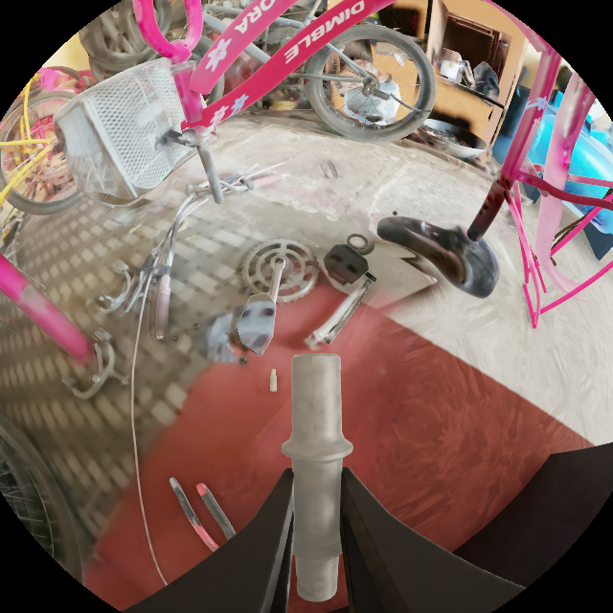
> From the camera, how far is the point at (331, 439)? Tell me briefly.
About 67 millimeters from the camera.
> i need the depth for the grey bicycle at (360, 33)
Answer in a sentence.
I'd say 433 millimeters.
> Are the camera and the bicycle crankset at (260, 321) more than 200 millimeters apart? Yes or no?
Yes.
> Order the grey crank axle at (319, 434) and the brake caliper at (100, 382) by distance to the camera: which is closest? Tell me briefly.
The grey crank axle.
> The point at (409, 142) is less than 300 millimeters from camera, true? Yes or no?
No.
> Tell me how far into the scene the yellow bicycle at (68, 201) sits, measured from the camera. Tell me briefly.
Somewhere near 575 millimeters.
> Tell me how far into the scene the point at (317, 484) sits, measured from the camera. Tell me briefly.
Roughly 62 millimeters from the viewpoint.
